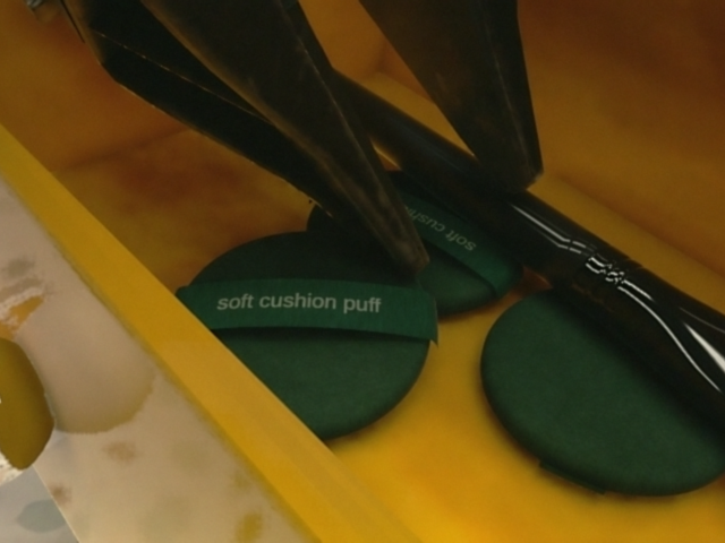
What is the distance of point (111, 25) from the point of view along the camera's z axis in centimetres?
14.3

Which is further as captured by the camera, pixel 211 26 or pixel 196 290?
pixel 196 290

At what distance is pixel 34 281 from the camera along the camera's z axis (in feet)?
0.280

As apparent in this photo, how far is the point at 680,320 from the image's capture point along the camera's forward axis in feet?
0.499

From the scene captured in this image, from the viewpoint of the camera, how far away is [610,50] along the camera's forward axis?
0.661ft

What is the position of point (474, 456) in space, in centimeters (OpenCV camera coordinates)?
(2.1, 3.5, 15.1)

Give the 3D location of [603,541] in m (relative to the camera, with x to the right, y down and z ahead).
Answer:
(0.042, 0.047, 0.139)

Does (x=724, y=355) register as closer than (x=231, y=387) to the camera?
No

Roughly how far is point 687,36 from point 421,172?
0.225ft

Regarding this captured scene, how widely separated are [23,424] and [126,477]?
0.023 m

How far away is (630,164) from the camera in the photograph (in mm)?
209

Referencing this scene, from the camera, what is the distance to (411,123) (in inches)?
8.04

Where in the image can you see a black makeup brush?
(595, 279)

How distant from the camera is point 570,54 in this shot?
0.693ft

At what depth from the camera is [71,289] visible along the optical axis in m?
0.074

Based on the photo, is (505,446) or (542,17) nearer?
(505,446)

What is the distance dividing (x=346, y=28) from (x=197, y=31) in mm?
151

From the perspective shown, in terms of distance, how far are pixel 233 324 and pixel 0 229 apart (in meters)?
0.069
